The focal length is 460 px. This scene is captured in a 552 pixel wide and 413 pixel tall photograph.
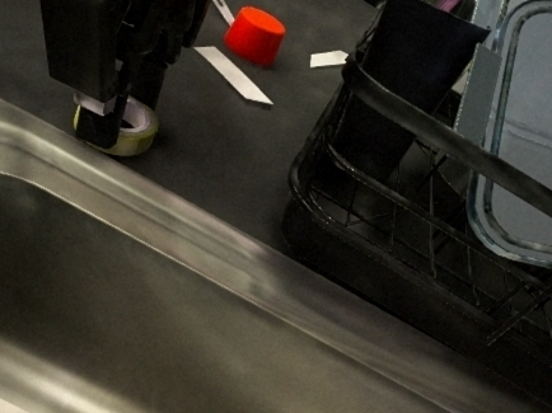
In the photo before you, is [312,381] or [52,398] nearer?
[312,381]

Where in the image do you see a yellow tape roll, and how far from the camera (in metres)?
(140,113), 0.292 metres

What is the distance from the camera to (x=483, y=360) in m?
0.27

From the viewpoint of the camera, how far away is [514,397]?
11.07 inches

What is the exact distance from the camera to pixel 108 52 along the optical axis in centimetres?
19.7

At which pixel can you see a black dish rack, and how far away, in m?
(342, 211), 0.314 m

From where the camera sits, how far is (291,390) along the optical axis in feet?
0.92

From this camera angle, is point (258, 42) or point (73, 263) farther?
point (258, 42)

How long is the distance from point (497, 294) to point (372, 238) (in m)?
0.11

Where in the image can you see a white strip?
(235, 81)

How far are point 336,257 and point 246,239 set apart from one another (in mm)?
52

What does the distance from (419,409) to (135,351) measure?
166mm

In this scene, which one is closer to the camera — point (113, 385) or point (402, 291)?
point (402, 291)

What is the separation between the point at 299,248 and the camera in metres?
0.27

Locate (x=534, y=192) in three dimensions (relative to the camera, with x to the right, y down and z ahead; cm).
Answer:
(11.0, -0.6, 19.0)

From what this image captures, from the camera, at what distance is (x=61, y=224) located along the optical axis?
0.25 meters

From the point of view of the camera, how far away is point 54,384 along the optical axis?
0.998 feet

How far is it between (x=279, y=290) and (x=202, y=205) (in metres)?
0.07

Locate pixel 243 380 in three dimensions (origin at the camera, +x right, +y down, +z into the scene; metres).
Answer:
(-0.017, 0.099, 0.287)

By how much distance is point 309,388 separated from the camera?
0.904ft
